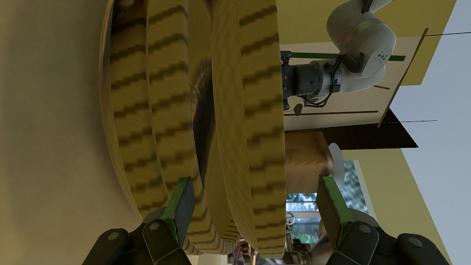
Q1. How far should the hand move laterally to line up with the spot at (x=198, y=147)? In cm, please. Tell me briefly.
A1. 7.6 cm left.

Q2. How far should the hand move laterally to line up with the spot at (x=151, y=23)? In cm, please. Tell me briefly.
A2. 7.0 cm left.

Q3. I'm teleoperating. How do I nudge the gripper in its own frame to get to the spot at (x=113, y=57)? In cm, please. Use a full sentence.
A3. Move the gripper 9.7 cm left, 8.1 cm up and 1.5 cm forward.

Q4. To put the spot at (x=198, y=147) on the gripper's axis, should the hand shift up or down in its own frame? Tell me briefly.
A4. Move down.

